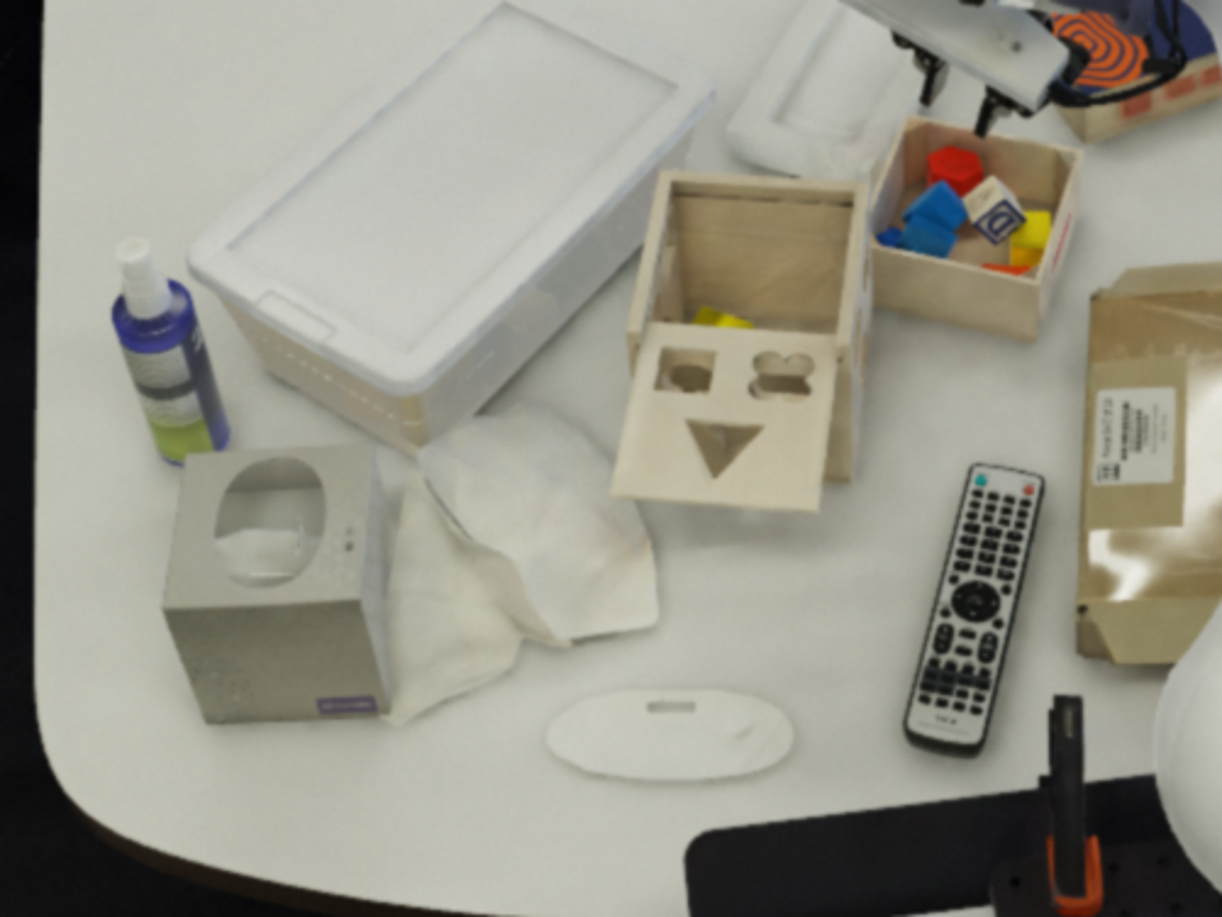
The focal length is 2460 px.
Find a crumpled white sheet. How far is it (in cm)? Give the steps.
Location: (523, 567)
Endpoints: (439, 437), (519, 641)
Span in pixels = √((519 − 439)² + (641 − 437)²) = 219 px
Real span ≈ 13.6 cm
Distance from the camera = focal length × real span / span in pixels = 2460 × 13.6 / 219 = 152.8 cm
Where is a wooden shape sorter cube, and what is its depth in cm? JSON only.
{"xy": [689, 408], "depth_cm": 149.2}
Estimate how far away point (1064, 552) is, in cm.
156.5
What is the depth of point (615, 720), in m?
1.484
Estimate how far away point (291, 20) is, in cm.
193.6
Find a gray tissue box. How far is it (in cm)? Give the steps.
Location: (281, 606)
Endpoints: (274, 449), (284, 721)
Span in pixels = √((284 − 274)² + (721 − 449)²) = 272 px
Real span ≈ 16.7 cm
Distance from the camera = focal length × real span / span in pixels = 2460 × 16.7 / 272 = 151.0 cm
